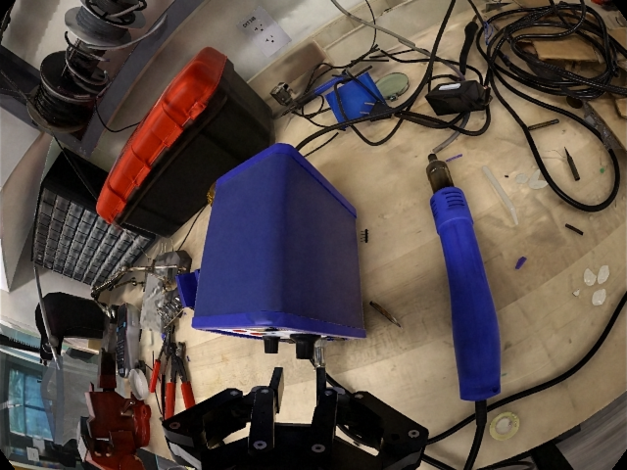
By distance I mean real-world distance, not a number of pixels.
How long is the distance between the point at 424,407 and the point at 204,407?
18.4 cm

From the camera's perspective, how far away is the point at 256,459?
0.082 m

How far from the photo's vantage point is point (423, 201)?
266 mm

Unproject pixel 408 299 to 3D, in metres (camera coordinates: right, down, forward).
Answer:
(0.092, 0.062, 0.237)

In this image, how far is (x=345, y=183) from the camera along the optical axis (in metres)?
0.341

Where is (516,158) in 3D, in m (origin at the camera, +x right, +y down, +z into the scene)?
(0.220, -0.083, 0.215)

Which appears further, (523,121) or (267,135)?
(267,135)

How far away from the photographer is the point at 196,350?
39.0 centimetres

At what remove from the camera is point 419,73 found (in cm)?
34.0

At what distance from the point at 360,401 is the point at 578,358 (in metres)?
0.194

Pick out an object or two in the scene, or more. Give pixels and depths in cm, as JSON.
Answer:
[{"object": "blue hot air station", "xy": [281, 232], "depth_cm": 17.7}, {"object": "heat gun", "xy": [473, 359], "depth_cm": 13.8}]

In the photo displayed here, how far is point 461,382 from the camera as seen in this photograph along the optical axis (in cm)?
14.7

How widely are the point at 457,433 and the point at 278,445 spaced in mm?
171

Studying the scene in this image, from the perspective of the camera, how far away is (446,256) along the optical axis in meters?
0.201

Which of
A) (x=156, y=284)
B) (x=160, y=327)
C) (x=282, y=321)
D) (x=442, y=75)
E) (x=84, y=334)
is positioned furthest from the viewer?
(x=84, y=334)

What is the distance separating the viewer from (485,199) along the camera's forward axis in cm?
22.5

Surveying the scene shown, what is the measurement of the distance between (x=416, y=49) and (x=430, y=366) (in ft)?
1.445

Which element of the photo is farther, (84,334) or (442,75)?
(84,334)
